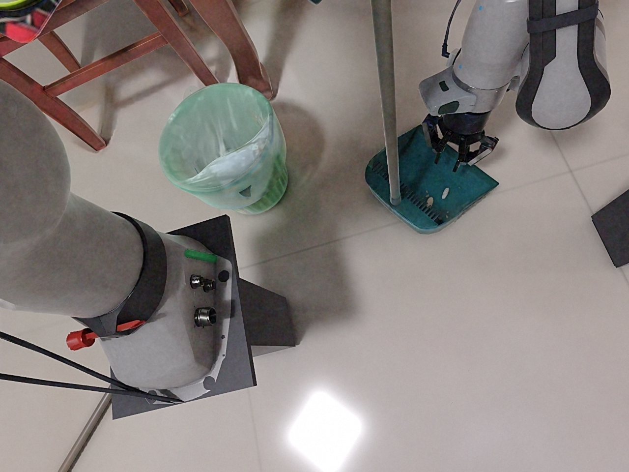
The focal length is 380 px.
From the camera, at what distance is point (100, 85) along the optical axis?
1227 millimetres

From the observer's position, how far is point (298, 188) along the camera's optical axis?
3.168 ft

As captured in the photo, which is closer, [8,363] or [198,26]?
[8,363]

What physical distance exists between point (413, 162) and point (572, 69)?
1.581ft

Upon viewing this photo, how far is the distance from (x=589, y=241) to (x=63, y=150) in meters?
0.903

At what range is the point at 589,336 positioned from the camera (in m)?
0.737

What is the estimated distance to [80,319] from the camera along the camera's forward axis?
389 millimetres

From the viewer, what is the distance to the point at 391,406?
30.73 inches

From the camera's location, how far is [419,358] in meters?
0.794

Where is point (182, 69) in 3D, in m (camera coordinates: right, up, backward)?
(-0.400, 0.504, -1.166)

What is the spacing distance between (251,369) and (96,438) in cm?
68.8

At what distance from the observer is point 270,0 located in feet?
3.819

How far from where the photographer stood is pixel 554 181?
2.727ft

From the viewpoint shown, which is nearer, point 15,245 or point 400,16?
point 15,245

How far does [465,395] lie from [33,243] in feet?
2.524

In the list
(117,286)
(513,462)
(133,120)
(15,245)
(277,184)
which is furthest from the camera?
(133,120)

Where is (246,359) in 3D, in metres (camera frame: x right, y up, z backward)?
(-0.083, -0.152, -0.473)
